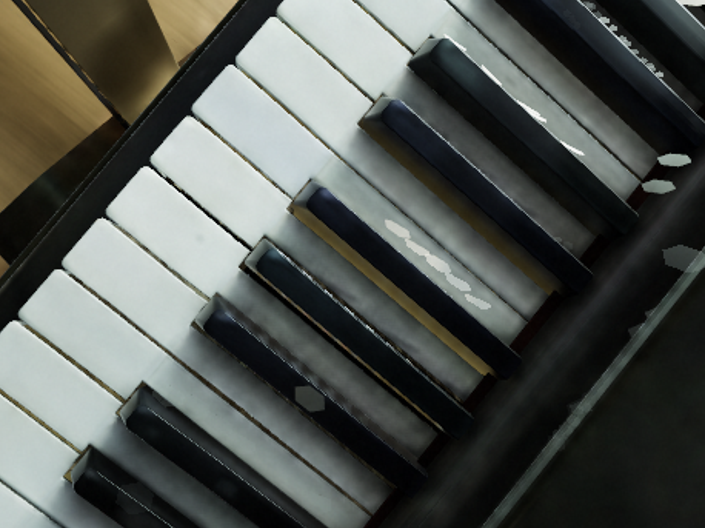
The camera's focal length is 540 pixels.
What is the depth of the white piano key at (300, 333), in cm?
19.8
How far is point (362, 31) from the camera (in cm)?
20.0
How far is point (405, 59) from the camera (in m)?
0.201
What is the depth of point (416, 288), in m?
0.194
